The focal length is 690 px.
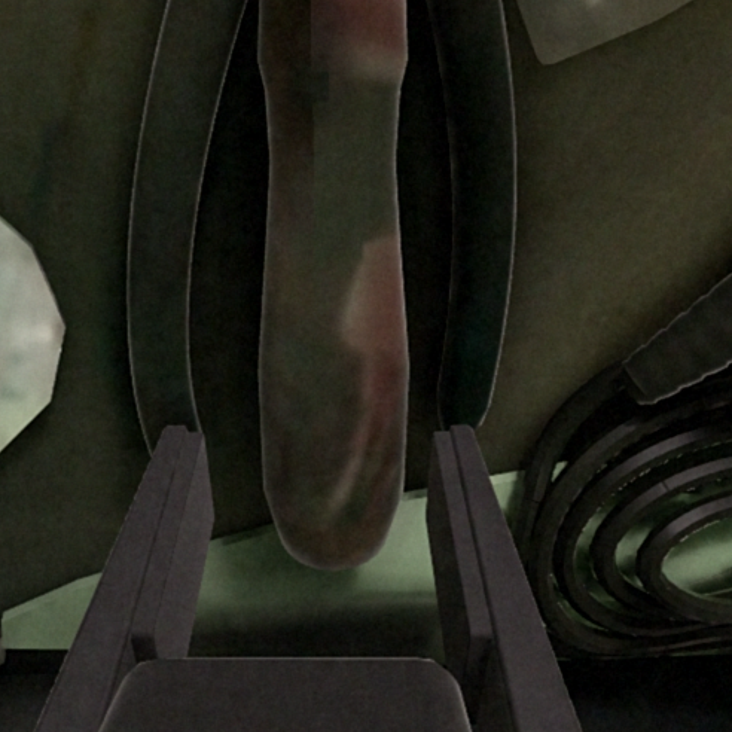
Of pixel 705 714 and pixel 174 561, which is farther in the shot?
pixel 705 714

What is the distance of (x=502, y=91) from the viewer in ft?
0.395

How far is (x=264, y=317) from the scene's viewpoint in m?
0.131

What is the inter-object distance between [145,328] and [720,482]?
16.1cm

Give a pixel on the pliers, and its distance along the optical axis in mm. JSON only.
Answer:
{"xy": [194, 55], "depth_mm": 105}

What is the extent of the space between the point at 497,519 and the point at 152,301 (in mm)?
73

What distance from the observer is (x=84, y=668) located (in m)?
0.087

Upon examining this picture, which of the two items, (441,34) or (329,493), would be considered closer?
(441,34)

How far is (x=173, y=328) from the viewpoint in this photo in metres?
0.132

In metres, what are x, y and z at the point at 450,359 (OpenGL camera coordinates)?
(0.019, 0.002, -0.157)

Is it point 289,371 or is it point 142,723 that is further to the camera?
point 289,371

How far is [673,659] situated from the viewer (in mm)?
264

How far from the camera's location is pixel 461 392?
15.9 cm

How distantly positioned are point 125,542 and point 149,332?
1.71 inches

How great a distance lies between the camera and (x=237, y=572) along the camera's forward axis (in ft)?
0.602

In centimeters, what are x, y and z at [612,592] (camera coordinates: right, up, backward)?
(6.5, -6.0, -19.2)

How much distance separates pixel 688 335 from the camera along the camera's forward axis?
16.2cm

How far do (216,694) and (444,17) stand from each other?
106 millimetres
